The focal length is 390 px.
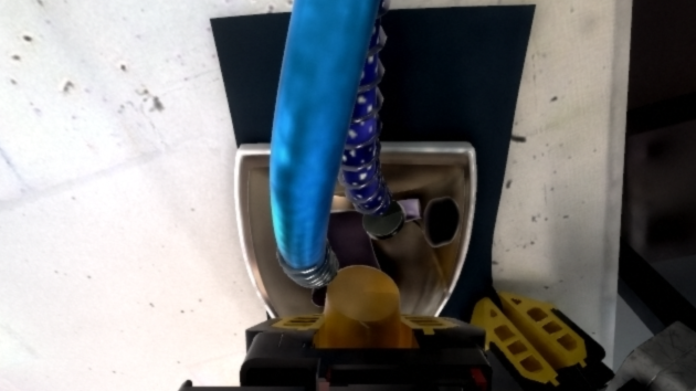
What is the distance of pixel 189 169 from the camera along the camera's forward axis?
235 mm

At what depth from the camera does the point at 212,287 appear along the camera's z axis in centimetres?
28.2

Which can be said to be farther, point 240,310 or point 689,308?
point 689,308

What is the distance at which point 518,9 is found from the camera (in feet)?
0.628

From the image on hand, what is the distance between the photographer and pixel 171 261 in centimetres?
27.0

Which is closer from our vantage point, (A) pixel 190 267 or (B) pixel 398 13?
(B) pixel 398 13

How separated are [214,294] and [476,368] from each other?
22.4cm

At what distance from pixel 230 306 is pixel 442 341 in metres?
0.206

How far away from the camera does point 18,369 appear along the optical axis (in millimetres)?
324

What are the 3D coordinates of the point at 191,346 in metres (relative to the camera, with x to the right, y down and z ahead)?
(-0.126, 0.121, 0.313)

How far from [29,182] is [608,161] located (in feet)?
1.159

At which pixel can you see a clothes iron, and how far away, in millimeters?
(317, 207), 70 millimeters

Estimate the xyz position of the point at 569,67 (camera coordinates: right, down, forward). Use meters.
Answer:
(0.119, -0.069, 0.208)

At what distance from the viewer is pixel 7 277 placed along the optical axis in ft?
0.901

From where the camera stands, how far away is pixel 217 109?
0.710 feet

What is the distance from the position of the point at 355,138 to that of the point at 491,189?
0.549 feet

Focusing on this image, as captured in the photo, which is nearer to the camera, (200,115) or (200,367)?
(200,115)

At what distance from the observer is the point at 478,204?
0.814 ft
